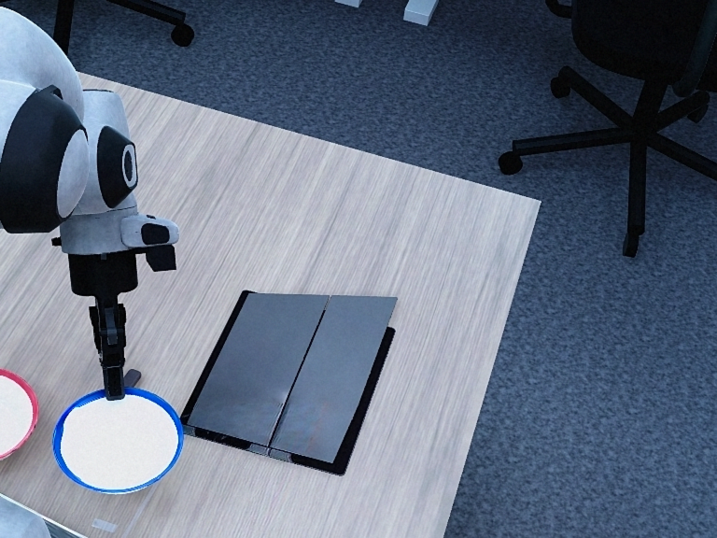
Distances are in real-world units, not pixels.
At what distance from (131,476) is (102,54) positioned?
2.034 m

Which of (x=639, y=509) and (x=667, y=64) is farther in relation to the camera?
(x=667, y=64)

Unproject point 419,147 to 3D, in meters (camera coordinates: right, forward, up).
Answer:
(0.151, 3.141, 0.301)

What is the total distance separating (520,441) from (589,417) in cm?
16.6

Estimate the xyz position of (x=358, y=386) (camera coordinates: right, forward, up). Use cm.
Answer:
(0.1, 162.2, -15.0)

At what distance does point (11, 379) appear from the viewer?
1533 mm

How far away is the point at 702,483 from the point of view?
8.238 ft

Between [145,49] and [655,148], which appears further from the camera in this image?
[145,49]

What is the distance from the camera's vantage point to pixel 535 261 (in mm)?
2900

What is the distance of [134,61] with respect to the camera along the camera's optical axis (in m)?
3.254

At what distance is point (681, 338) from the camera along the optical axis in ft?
9.128

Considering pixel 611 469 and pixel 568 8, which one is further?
pixel 568 8

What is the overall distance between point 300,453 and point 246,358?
6.39 inches

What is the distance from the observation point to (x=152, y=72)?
3230mm

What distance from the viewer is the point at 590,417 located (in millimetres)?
2596

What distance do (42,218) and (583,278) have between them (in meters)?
2.100

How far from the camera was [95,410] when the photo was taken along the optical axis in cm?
146.2
